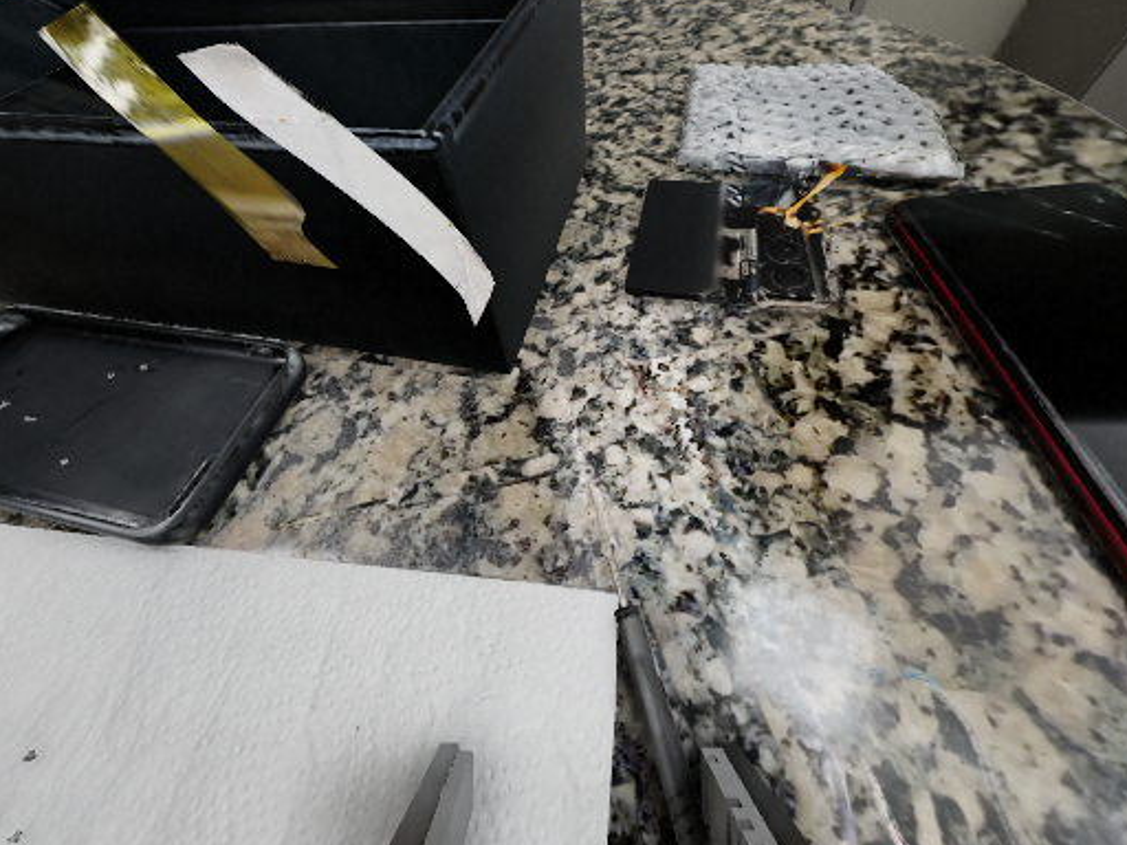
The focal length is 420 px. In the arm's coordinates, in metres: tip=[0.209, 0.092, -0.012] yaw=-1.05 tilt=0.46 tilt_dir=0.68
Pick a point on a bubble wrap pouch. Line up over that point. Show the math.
Bubble wrap pouch: at (846, 130)
Where the gripper would land: (589, 772)
Error right in the image ≈ 0.121 m
Error up in the image ≈ 0.221 m
Image right, in the arm's axes = (cos(yaw), sin(yaw)) = (cos(-1.05), sin(-1.05)) = (0.498, -0.867)
Image up, in the arm's axes = (-sin(yaw), cos(yaw)) = (0.867, 0.498)
Move = error right · image right + error up · image up = 0.121 · (0.498, -0.867) + 0.221 · (0.867, 0.498) = (0.252, 0.005) m
New position = tip + move = (0.209, 0.092) + (0.252, 0.005) = (0.461, 0.097) m
Distance to move = √(0.252² + 0.005²) = 0.252 m
Lined up to begin with (within 0.02 m)? 0.252 ≥ 0.02, so no
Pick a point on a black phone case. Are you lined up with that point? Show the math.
Black phone case: at (126, 447)
Where the gripper would land: (589, 772)
Error right in the image ≈ -0.146 m
Error up in the image ≈ 0.080 m
Image right, in the arm's axes = (cos(yaw), sin(yaw)) = (cos(-1.05), sin(-1.05)) = (0.498, -0.867)
Image up, in the arm's axes = (-sin(yaw), cos(yaw)) = (0.867, 0.498)
Move = error right · image right + error up · image up = -0.146 · (0.498, -0.867) + 0.080 · (0.867, 0.498) = (-0.003, 0.166) m
New position = tip + move = (0.209, 0.092) + (-0.003, 0.166) = (0.206, 0.258) m
Distance to move = √((-0.003)² + 0.166²) = 0.166 m
Lined up (within 0.02 m)? 0.166 ≥ 0.02, so no
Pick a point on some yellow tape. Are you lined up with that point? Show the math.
Yellow tape: at (258, 194)
Where the gripper would land: (589, 772)
Error right in the image ≈ -0.073 m
Error up in the image ≈ 0.114 m
Image right, in the arm's axes = (cos(yaw), sin(yaw)) = (cos(-1.05), sin(-1.05)) = (0.498, -0.867)
Image up, in the arm's axes = (-sin(yaw), cos(yaw)) = (0.867, 0.498)
Move = error right · image right + error up · image up = -0.073 · (0.498, -0.867) + 0.114 · (0.867, 0.498) = (0.062, 0.120) m
New position = tip + move = (0.209, 0.092) + (0.062, 0.120) = (0.271, 0.212) m
Distance to move = √(0.062² + 0.120²) = 0.135 m
Lined up (within 0.02 m)? 0.135 ≥ 0.02, so no
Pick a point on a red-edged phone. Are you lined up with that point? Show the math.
Red-edged phone: at (1117, 401)
Where the gripper would land: (589, 772)
Error right in the image ≈ 0.142 m
Error up in the image ≈ 0.079 m
Image right, in the arm's axes = (cos(yaw), sin(yaw)) = (cos(-1.05), sin(-1.05)) = (0.498, -0.867)
Image up, in the arm's axes = (-sin(yaw), cos(yaw)) = (0.867, 0.498)
Move = error right · image right + error up · image up = 0.142 · (0.498, -0.867) + 0.079 · (0.867, 0.498) = (0.139, -0.084) m
New position = tip + move = (0.209, 0.092) + (0.139, -0.084) = (0.348, 0.008) m
Distance to move = √(0.139² + (-0.084)²) = 0.162 m
Lined up (within 0.02 m)? 0.162 ≥ 0.02, so no
